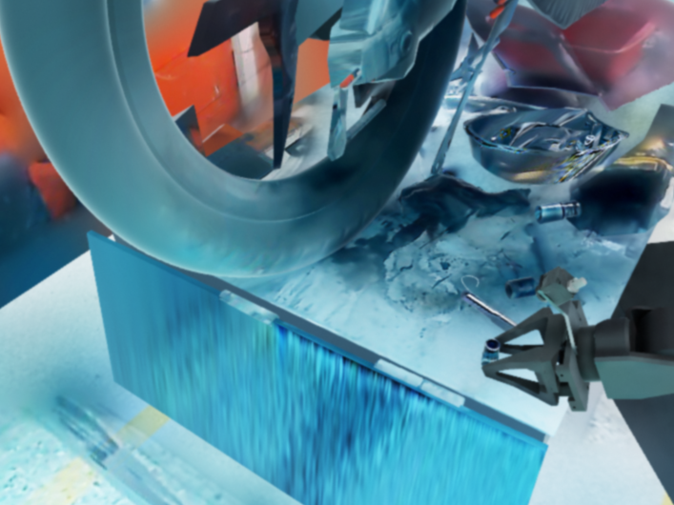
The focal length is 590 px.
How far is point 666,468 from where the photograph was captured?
1.102m

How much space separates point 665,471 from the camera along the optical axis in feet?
3.630

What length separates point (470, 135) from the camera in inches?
37.85

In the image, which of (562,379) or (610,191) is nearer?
(562,379)

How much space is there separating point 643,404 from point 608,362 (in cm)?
72.8

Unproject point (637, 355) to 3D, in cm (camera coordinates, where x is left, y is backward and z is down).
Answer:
(-27.8, -54.0, 9.4)

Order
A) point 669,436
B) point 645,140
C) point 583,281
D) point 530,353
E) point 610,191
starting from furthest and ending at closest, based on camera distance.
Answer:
point 669,436 > point 645,140 > point 610,191 > point 530,353 > point 583,281

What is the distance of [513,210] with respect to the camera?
2.870ft

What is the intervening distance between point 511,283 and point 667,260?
0.778m

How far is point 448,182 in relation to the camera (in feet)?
2.986

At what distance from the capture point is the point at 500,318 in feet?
2.293

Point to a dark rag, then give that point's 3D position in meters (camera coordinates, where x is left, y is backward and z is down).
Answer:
(445,195), at (-0.171, -0.892, -0.085)

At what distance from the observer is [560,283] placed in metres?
0.552

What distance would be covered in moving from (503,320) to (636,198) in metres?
0.274

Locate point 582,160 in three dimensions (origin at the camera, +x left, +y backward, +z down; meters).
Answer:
(-0.379, -0.897, -0.139)

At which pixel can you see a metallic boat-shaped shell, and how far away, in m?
(563, 130), 0.965 m

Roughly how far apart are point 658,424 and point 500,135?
0.633m

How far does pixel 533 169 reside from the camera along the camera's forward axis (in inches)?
35.72

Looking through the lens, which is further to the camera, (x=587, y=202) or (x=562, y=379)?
(x=587, y=202)
